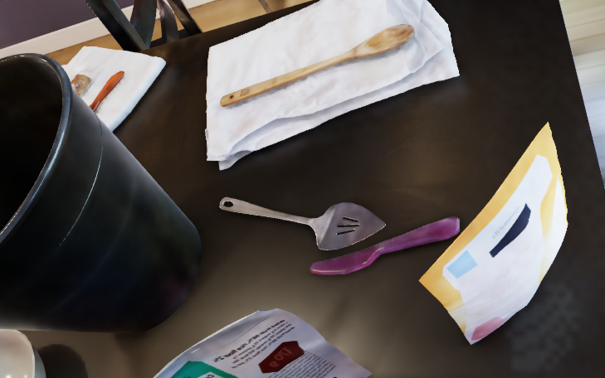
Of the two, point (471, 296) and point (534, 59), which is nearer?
point (471, 296)

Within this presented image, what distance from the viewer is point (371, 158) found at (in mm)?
629

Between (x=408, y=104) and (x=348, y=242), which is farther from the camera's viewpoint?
(x=408, y=104)

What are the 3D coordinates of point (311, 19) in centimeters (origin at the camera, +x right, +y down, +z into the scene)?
(1.6, -26.6, 79.0)

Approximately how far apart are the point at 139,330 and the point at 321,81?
0.399m

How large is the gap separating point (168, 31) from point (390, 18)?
2.541ft

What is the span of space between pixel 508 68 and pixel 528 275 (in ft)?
1.001

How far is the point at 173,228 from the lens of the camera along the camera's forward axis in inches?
24.20

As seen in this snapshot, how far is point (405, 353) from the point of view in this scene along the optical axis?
500mm

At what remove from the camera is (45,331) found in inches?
29.26

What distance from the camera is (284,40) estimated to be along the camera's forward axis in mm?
794

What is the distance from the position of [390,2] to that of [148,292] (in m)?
0.514

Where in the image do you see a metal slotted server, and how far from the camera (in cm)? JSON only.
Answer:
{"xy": [324, 233], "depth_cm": 60.8}

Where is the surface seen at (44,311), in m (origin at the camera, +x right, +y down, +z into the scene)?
(-0.239, 0.114, 0.508)

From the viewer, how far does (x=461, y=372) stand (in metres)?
0.468

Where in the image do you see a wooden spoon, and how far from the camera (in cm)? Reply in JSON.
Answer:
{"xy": [372, 46], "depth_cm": 69.2}

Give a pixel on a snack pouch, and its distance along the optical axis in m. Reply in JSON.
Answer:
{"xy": [506, 240], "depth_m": 0.356}

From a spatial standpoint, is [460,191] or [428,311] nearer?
[428,311]

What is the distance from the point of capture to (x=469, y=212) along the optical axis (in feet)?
1.759

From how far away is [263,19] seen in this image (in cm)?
86.6
